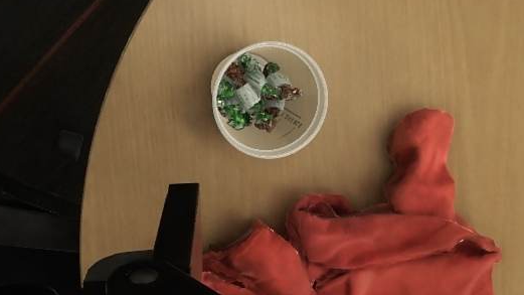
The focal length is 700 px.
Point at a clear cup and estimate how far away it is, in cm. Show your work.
Location: (287, 135)
Endpoints: (218, 125), (322, 73)
Size in the image = √((322 − 218)² + (125 − 73)²) = 116 px
Actual size ≈ 9.2 cm
Depth = focal length × actual size / size in the image = 700 × 9.2 / 116 = 55.5 cm
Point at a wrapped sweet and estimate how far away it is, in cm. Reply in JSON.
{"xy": [251, 99], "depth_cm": 60.6}
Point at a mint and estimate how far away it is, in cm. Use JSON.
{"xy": [286, 91], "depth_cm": 60.0}
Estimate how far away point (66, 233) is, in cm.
75.8
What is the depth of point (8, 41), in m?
1.280
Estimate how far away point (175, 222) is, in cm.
13.7
